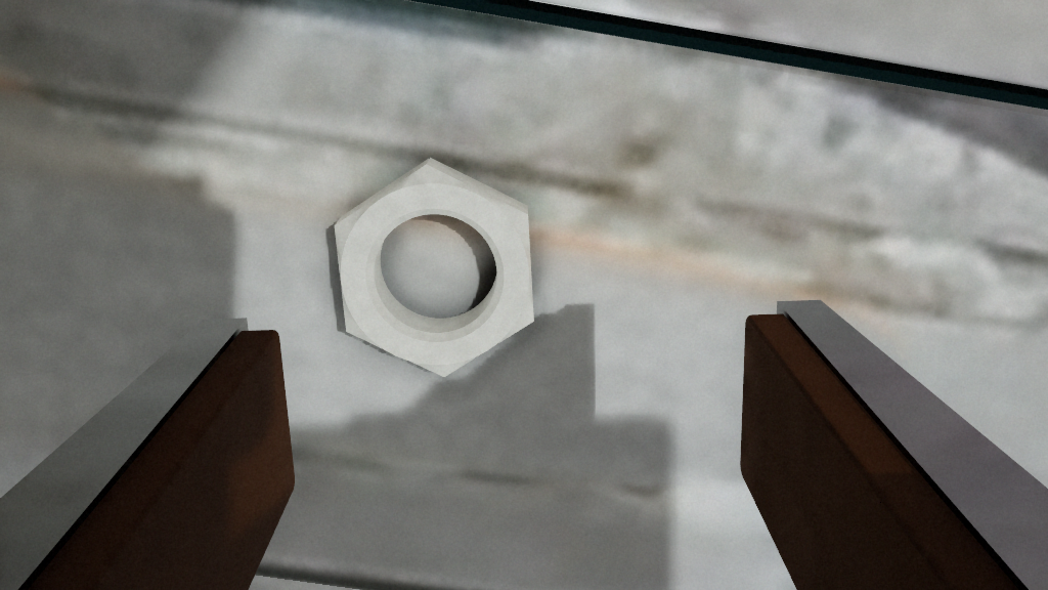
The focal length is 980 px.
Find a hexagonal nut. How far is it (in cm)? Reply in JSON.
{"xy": [358, 244], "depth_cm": 12.0}
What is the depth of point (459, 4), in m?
0.124
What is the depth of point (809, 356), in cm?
7.3
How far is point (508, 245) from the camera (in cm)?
12.0
